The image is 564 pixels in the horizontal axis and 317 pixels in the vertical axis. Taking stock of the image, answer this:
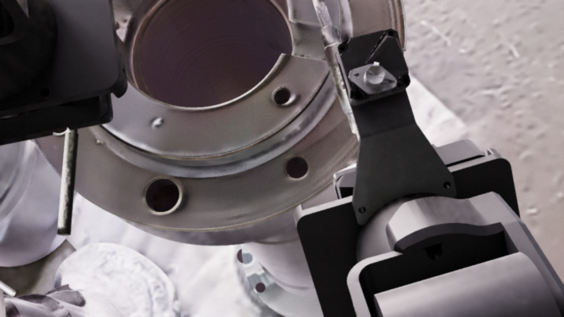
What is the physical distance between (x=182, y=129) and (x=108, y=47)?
0.615ft

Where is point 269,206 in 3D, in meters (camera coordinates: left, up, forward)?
(0.008, -0.031, 0.494)

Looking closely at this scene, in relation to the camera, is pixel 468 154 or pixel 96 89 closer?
pixel 96 89

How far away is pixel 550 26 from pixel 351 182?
4.244 ft

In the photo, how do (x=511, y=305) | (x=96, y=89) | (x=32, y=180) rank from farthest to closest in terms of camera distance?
(x=32, y=180), (x=96, y=89), (x=511, y=305)

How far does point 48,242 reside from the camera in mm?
1446

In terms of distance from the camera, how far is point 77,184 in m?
0.512

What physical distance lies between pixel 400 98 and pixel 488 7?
1.299 m

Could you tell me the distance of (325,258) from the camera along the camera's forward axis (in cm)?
35.7

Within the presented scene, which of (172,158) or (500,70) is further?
(500,70)

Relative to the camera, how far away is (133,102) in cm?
50.5

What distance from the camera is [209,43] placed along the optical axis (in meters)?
0.661

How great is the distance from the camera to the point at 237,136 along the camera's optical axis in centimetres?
49.0

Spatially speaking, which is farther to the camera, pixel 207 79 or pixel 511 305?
pixel 207 79

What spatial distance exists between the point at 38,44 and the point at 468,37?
1.336 m

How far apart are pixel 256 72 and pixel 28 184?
0.695m

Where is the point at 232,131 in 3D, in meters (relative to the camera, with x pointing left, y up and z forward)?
(0.032, 0.017, 0.492)

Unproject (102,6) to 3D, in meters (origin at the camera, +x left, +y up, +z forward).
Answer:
(0.074, 0.063, 0.316)

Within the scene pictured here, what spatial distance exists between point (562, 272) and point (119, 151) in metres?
1.095

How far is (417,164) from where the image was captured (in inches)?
13.39

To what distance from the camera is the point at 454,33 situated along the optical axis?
153.8cm

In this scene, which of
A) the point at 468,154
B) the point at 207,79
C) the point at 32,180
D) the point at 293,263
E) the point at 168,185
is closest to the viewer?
the point at 468,154

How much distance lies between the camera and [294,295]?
138.2cm
